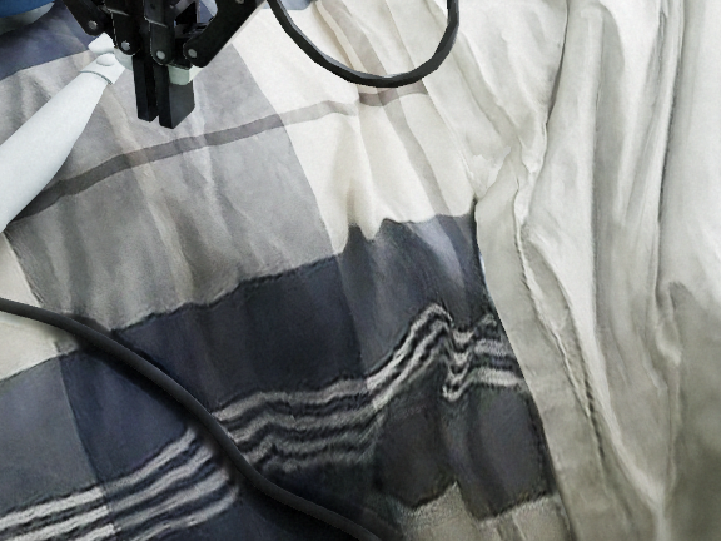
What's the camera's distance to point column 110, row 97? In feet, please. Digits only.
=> 4.2
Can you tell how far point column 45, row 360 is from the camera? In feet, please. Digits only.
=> 3.9
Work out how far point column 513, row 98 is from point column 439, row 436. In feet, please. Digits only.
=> 0.6
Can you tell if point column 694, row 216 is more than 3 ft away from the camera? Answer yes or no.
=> Yes
